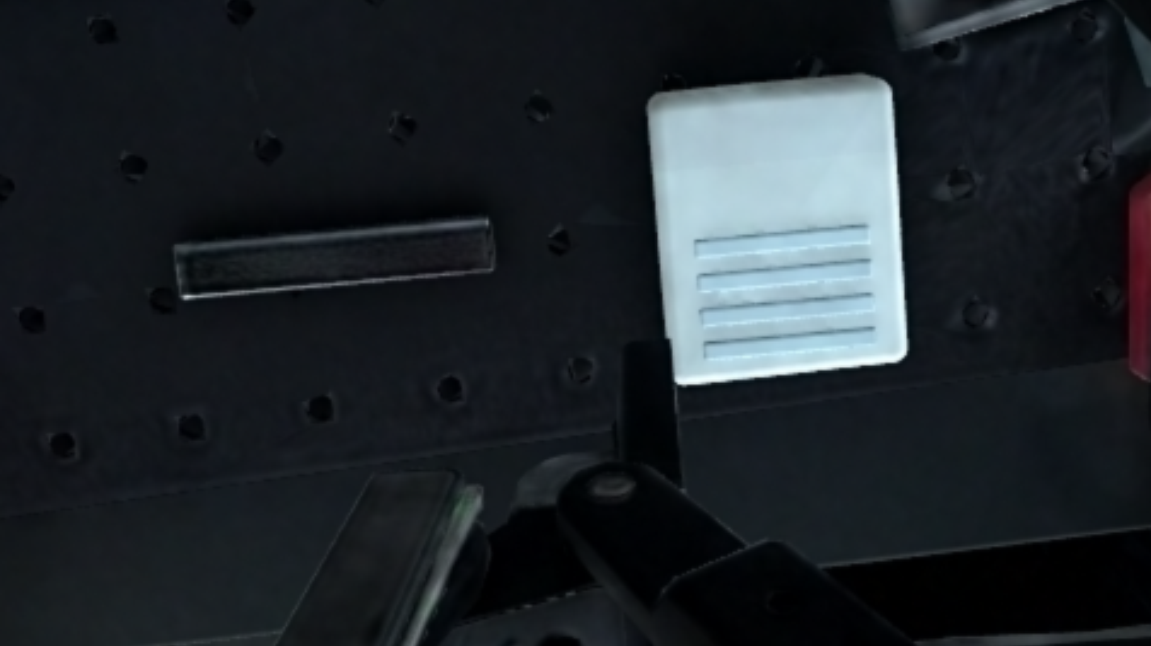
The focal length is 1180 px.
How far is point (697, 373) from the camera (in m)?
0.205
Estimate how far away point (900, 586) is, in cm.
30.4
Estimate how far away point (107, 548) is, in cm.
24.5
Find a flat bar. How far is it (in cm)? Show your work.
Location: (412, 257)
Endpoints: (177, 271), (493, 242)
Span in the image = √((493 − 177)² + (271 − 242)²) = 317 px
Physical span ≈ 5.9 cm
Depth = focal length × physical span ÷ span in the image = 1180 × 5.9 ÷ 317 = 22.0 cm
